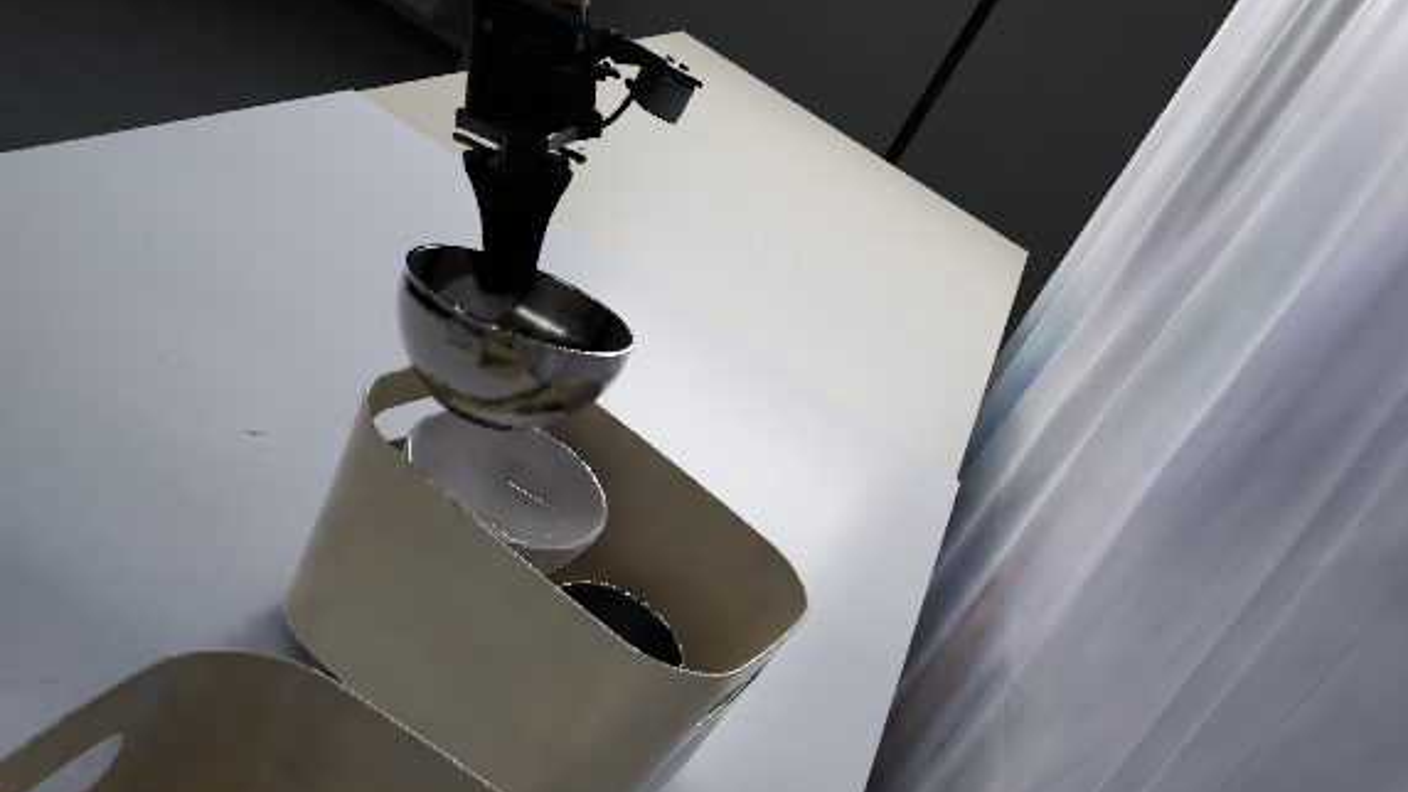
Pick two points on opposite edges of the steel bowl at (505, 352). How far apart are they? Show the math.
Physical size ≈ 10.8 cm
Opposite edges: (396, 310), (612, 381)
Size in the image = √((612 - 396)² + (381 - 310)²) = 227 px
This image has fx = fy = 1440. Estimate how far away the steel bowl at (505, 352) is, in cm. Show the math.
Depth = focal length · physical size / size in the image = 1440 · 10.8 / 227 = 68.5 cm
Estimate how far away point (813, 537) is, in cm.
119.5
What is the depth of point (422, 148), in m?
1.458
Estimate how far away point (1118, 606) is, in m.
0.886
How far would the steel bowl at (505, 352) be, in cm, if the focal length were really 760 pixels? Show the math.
Depth = focal length · physical size / size in the image = 760 · 10.8 / 227 = 36.2 cm
